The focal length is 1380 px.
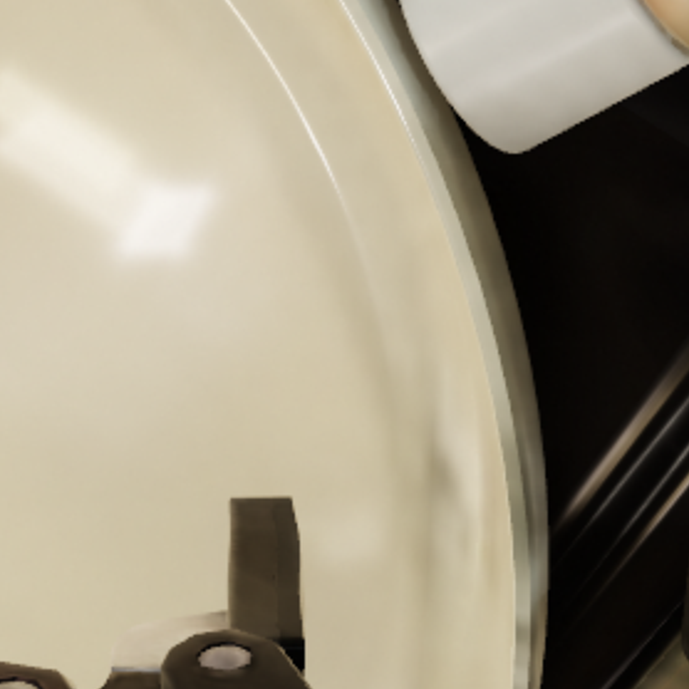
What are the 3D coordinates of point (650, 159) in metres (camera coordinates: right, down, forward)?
(0.045, -0.027, 0.210)

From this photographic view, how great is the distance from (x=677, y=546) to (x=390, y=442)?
4.7 cm

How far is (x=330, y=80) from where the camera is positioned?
20.1 centimetres

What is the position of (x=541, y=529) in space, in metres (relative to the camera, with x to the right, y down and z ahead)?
(0.024, 0.022, 0.167)

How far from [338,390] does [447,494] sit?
23mm

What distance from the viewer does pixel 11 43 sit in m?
0.217

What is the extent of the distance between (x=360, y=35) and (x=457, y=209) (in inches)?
0.83

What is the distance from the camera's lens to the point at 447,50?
0.150 metres

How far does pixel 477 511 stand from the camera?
206 mm

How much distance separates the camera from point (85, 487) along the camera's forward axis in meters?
0.234

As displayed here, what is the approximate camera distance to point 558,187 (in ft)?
0.704

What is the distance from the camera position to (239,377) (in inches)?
8.66

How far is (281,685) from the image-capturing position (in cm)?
11.6

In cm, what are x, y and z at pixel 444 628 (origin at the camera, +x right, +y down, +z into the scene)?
(1.6, 4.4, 21.6)

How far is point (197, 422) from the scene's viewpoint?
0.736 feet
